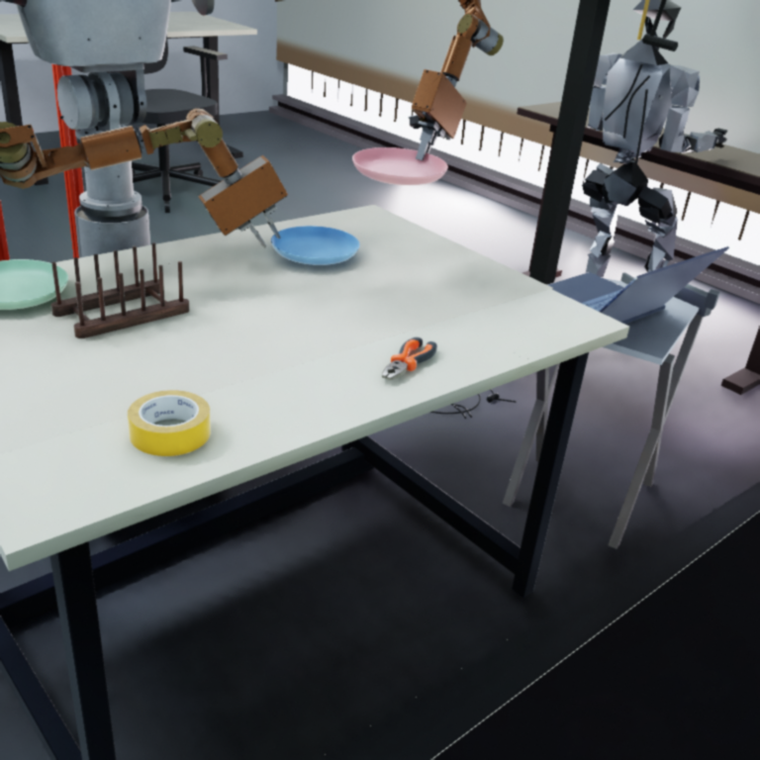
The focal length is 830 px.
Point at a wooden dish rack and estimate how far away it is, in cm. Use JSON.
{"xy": [62, 309], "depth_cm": 147.1}
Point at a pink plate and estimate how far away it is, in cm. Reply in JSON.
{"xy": [405, 163], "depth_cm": 174.7}
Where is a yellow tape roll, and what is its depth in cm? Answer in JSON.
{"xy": [167, 440], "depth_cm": 113.0}
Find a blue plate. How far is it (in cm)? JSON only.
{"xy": [292, 245], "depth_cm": 184.3}
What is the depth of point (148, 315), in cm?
147.6
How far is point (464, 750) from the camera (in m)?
1.64
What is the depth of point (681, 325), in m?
2.04
